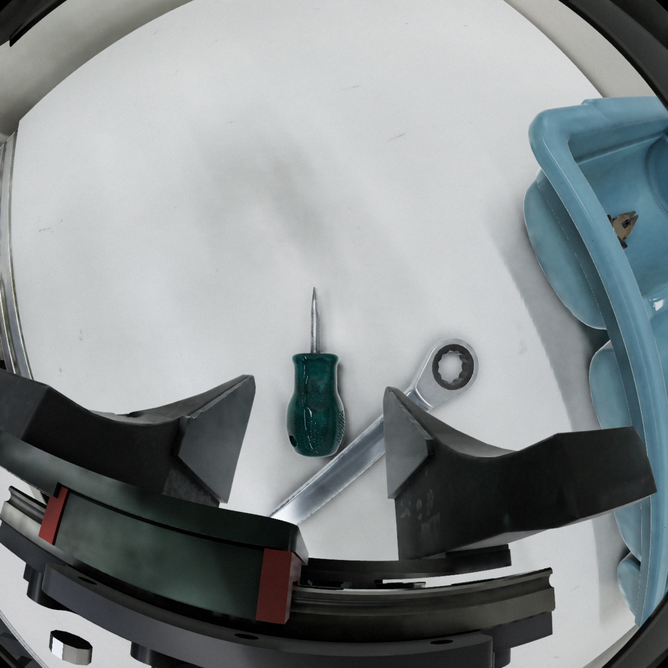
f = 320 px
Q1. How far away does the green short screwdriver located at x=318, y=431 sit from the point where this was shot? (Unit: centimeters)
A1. 16.7 cm

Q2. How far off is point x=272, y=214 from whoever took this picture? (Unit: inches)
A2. 8.2 in

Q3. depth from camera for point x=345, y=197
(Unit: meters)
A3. 0.209 m

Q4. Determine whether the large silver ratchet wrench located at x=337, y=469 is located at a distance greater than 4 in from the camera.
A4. Yes

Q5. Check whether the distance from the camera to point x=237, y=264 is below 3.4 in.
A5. No

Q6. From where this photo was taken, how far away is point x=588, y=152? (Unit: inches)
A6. 5.8 in

